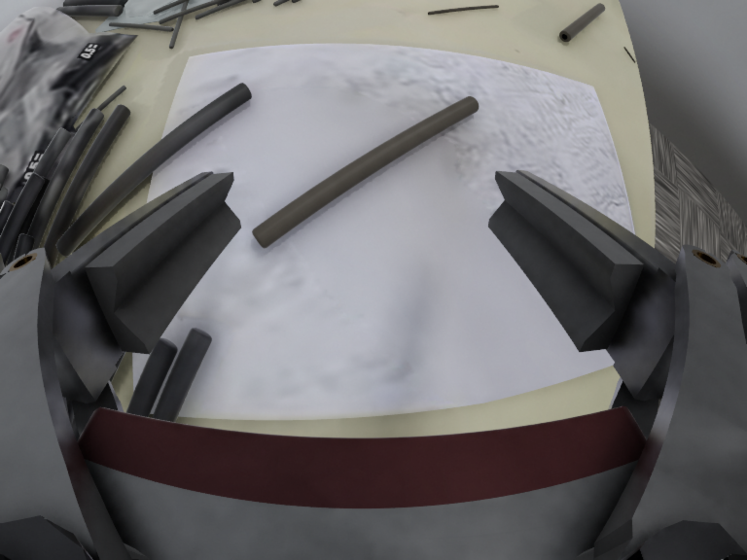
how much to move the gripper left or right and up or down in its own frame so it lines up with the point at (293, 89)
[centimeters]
3.9 cm left and 3.6 cm up

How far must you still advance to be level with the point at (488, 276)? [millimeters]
18 mm

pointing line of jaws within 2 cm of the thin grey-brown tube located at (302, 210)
No

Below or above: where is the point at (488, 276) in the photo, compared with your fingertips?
Below

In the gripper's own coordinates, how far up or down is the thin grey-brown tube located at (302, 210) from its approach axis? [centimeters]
1.7 cm down

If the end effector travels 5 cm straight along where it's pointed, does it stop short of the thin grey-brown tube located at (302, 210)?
No

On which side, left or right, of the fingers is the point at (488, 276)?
Right

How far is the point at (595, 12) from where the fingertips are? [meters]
0.340 m

